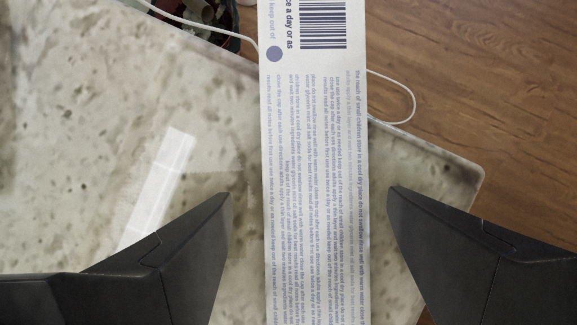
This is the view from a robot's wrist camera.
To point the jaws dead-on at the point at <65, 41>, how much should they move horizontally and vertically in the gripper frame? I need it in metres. 0.10 m to the left and 0.05 m up
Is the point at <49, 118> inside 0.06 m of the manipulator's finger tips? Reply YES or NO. NO
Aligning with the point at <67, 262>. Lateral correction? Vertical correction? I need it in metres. 0.10 m to the left and 0.03 m down
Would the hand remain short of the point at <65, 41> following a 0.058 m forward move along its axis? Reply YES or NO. NO
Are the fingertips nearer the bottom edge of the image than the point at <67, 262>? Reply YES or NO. NO
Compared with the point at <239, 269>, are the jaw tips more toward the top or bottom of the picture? top
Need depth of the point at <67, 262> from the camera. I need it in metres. approximately 0.13 m
